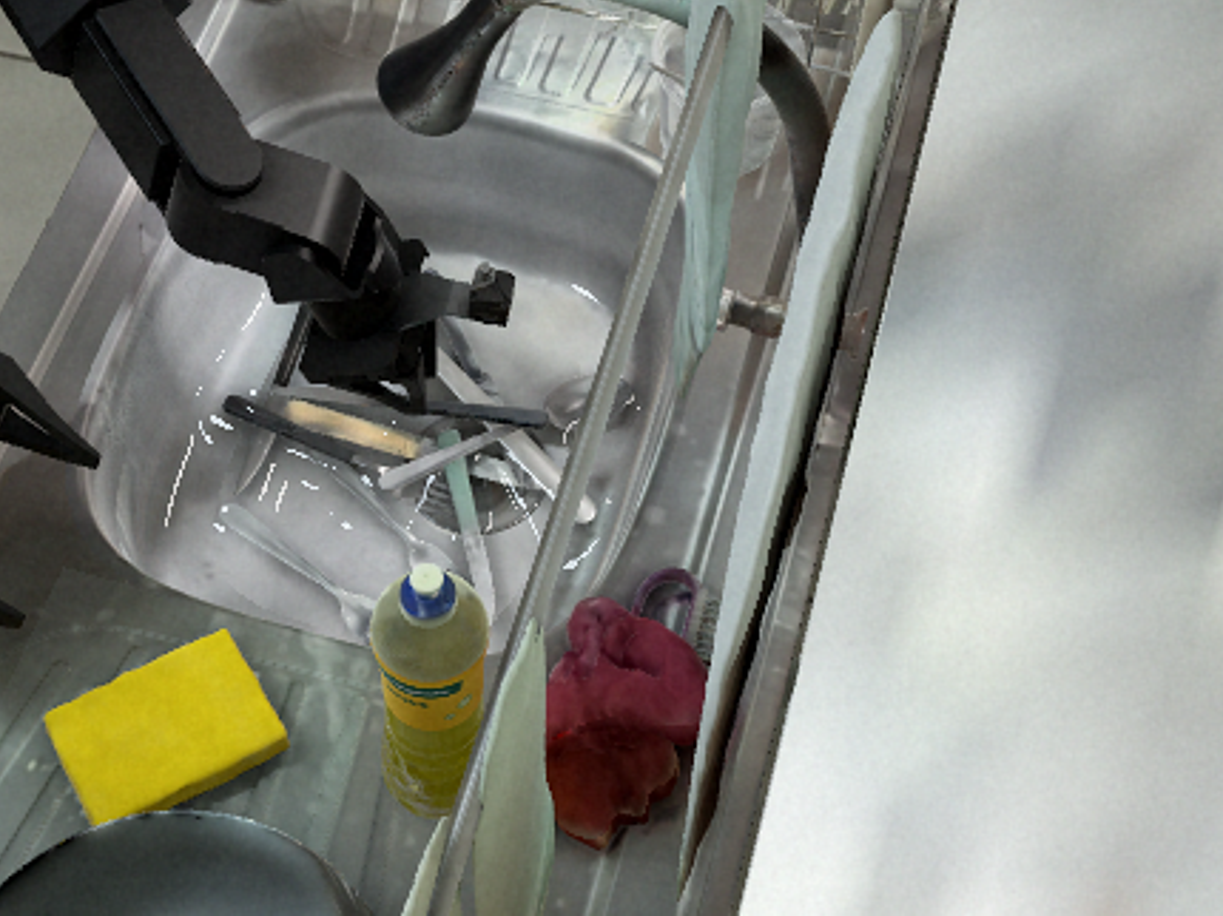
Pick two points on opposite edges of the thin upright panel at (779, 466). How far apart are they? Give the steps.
Real size ≈ 34.1 cm
Edges: (687, 881), (879, 20)
Size in pixels = √((879 − 687)² + (881 − 20)²) = 882 px
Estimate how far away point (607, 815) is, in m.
1.147
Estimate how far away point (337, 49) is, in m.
1.500
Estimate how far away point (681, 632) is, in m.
1.219
